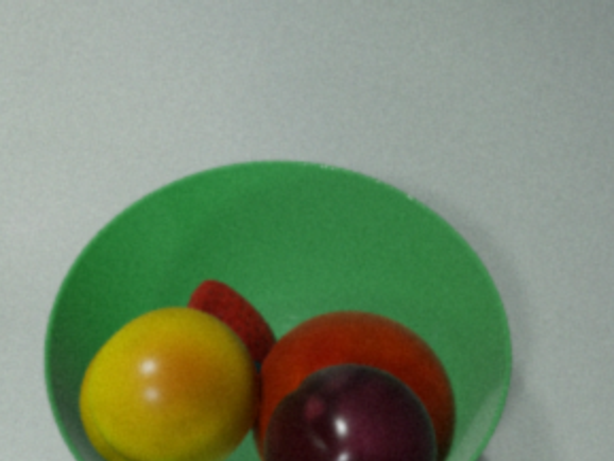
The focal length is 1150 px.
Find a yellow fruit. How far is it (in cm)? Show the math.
Location: (145, 402)
Edge pixels: (106, 460), (233, 333)
Span in pixels = √((233 − 106)² + (460 − 333)²) = 180 px
Real span ≈ 5.9 cm
Depth = focal length × real span ÷ span in pixels = 1150 × 5.9 ÷ 180 = 37.7 cm
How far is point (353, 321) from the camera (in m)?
0.39
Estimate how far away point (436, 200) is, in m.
0.52
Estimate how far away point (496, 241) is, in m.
0.51
